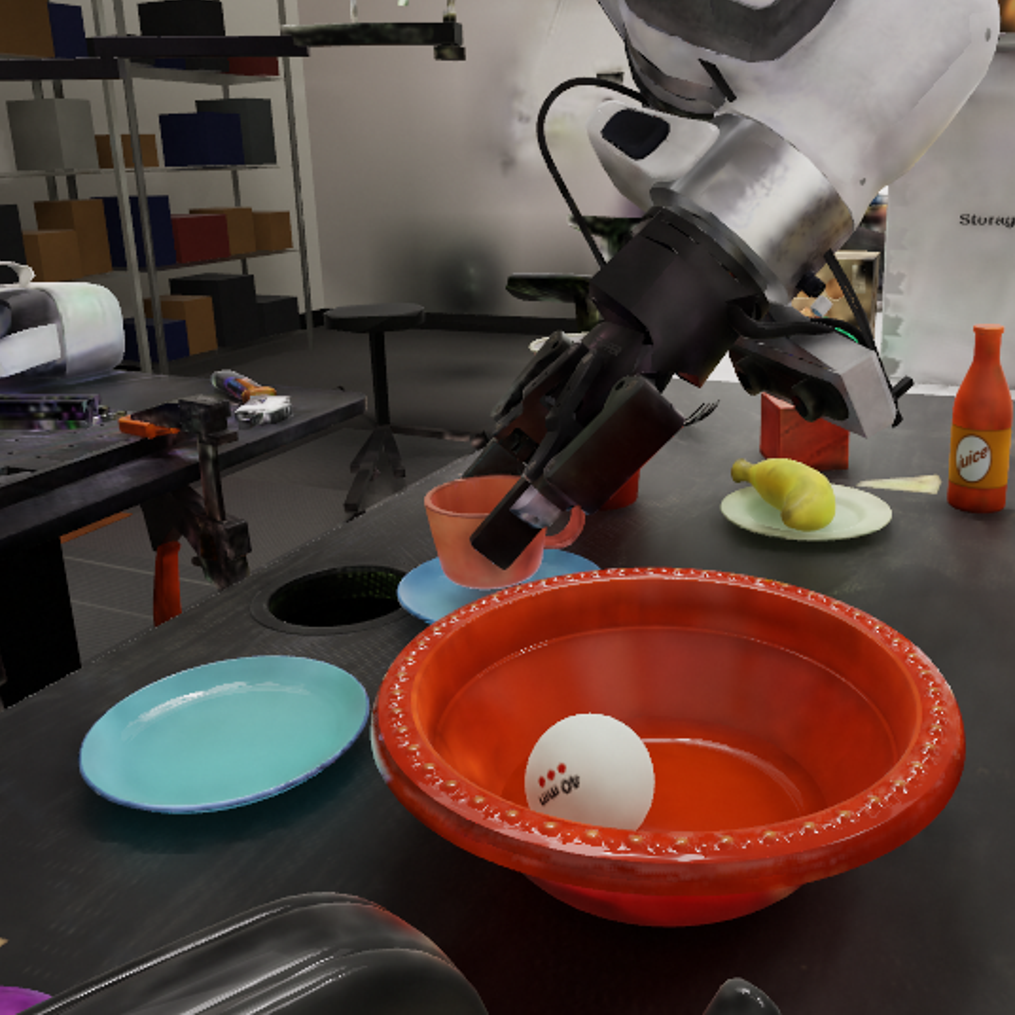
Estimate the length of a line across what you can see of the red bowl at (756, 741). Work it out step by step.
Real span ≈ 16.3 cm
Edge pixels: (371, 747), (965, 747)
Span in the image = 965 − 371 = 594 px
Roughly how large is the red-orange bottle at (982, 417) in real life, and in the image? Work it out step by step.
Real span ≈ 8.7 cm
Edge pixels: (975, 512), (986, 364)
Span in the image = √((986 − 975)² + (512 − 364)²) = 148 px
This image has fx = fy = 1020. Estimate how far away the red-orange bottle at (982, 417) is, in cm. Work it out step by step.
Depth = focal length × real span ÷ span in the image = 1020 × 8.7 ÷ 148 = 60.0 cm
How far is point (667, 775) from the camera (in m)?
0.351
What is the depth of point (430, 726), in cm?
31.5
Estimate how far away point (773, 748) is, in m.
0.358
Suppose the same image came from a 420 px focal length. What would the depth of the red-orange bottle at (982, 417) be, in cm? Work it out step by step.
Depth = focal length × real span ÷ span in the image = 420 × 8.7 ÷ 148 = 24.7 cm
